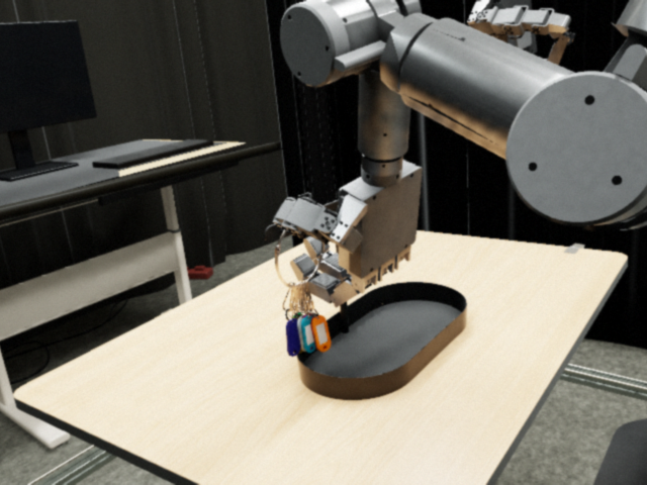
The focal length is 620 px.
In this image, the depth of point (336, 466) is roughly 61.8 cm.
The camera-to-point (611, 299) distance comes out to 198.2 cm.
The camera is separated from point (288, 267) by 117.6 cm.
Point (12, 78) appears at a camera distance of 198.9 cm.
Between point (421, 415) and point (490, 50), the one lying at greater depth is point (421, 415).
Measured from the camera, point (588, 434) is 165.5 cm away.
